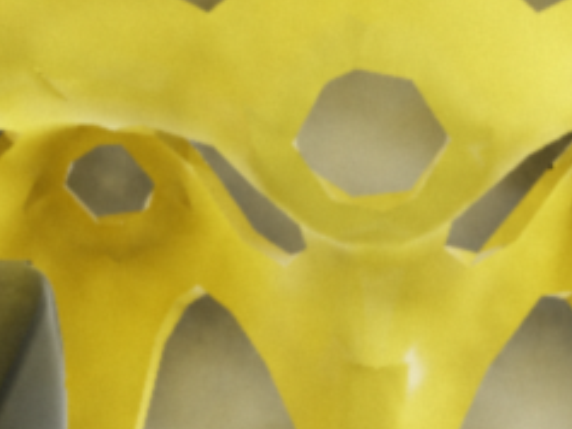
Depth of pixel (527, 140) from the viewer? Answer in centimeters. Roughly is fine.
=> 11 cm
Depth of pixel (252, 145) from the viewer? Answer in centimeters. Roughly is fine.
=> 11 cm
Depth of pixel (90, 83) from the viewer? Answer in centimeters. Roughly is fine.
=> 12 cm
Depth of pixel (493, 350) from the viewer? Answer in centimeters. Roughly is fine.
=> 14 cm
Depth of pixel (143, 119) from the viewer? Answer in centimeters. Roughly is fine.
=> 13 cm
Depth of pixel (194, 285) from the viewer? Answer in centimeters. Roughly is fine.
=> 16 cm
